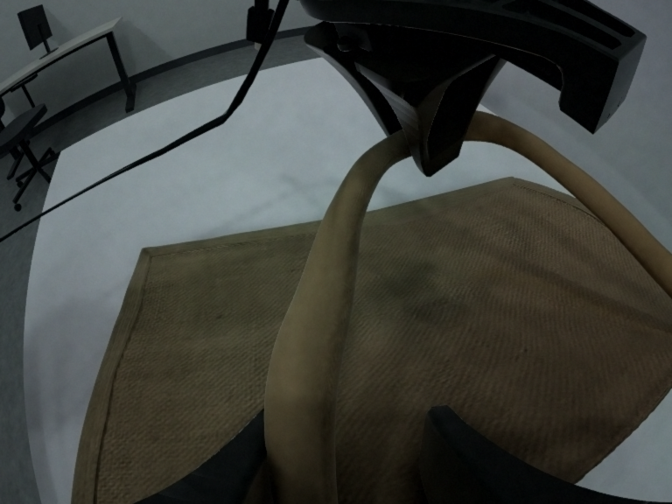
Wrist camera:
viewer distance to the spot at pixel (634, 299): 4.8 in.
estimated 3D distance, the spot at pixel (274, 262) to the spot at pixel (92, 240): 8.6 in.
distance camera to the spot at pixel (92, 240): 10.6 in.
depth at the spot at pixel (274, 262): 9.0 in.
